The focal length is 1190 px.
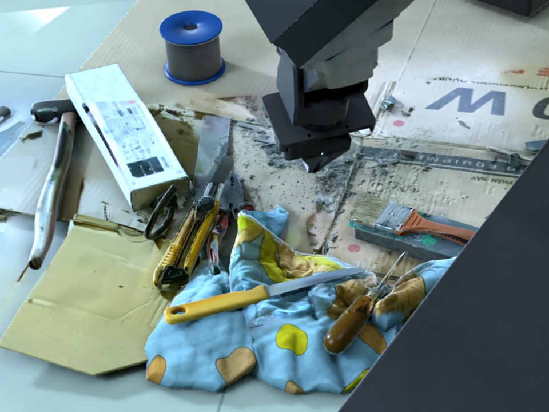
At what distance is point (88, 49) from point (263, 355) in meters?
0.599

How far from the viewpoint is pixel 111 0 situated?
1614 mm

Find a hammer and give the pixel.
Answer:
(49, 112)

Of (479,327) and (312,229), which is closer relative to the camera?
(479,327)

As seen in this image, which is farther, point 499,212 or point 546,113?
point 546,113

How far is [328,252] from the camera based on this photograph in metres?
1.199

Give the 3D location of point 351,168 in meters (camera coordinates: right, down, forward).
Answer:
(0.085, -0.041, 1.301)

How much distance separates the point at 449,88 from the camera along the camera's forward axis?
4.629 ft

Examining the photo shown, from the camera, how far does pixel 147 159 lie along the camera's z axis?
1259 mm

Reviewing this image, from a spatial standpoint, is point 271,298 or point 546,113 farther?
point 546,113

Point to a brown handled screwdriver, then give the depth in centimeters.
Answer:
(341,326), 105.9 centimeters

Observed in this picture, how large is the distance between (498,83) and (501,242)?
1.997 ft

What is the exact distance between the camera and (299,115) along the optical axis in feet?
3.754

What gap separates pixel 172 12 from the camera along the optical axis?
156.8 cm

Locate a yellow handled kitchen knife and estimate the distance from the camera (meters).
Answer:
[257, 293], 1.105 meters

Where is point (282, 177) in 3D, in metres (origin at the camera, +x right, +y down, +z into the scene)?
(0.008, -0.031, 1.294)

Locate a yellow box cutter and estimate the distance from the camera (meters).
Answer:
[185, 245], 1.180 meters

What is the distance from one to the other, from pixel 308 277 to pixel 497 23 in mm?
557

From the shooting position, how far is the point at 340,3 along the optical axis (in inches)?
30.12

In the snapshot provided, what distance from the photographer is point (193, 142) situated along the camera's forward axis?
134.8 centimetres

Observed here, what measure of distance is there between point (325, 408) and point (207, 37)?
1.734 ft

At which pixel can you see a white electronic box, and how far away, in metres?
(127, 125), 1.298 metres
